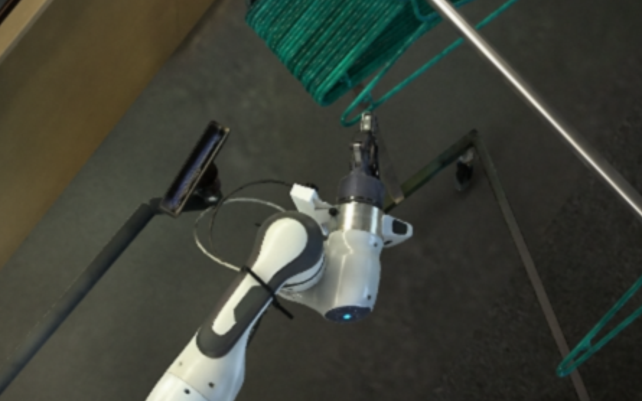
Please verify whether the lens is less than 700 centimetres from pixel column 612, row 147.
yes
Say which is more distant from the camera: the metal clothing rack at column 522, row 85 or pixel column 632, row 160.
pixel column 632, row 160
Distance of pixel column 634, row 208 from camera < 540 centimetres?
yes
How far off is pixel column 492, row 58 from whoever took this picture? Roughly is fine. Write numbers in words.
two hundred sixty-seven centimetres
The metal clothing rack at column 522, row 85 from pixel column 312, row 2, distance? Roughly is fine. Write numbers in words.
forty-eight centimetres
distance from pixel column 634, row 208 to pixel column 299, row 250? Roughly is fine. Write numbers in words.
fifty centimetres
